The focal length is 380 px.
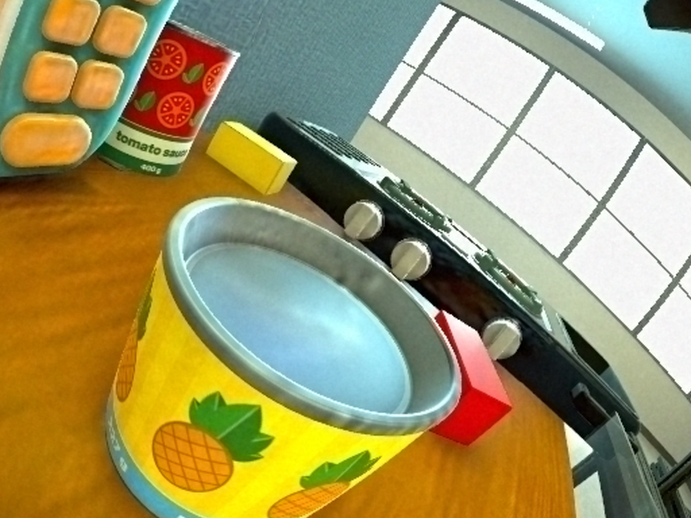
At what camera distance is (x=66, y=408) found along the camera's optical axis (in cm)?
6.9

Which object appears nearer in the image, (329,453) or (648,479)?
(329,453)

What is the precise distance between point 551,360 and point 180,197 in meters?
0.281

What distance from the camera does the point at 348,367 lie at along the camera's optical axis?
0.234 feet

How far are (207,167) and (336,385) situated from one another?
0.221 metres

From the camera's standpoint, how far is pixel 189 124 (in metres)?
0.185

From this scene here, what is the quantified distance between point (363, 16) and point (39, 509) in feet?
1.523

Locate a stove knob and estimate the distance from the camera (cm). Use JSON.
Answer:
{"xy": [502, 341], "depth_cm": 25.4}

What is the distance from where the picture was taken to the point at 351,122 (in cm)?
52.2

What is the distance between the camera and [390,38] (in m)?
0.439

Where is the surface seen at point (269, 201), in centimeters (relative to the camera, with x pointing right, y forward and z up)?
(-5.4, 26.2, 4.1)

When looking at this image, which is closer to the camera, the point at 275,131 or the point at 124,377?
the point at 124,377

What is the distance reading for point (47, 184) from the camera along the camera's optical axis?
12.5 centimetres

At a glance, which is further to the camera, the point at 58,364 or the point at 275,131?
the point at 275,131

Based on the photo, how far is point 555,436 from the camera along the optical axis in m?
0.223

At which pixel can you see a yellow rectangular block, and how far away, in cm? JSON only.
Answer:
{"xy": [235, 139], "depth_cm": 25.8}

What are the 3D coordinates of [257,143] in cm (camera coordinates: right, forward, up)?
(-6.3, 25.7, 8.3)

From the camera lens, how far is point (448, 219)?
364mm
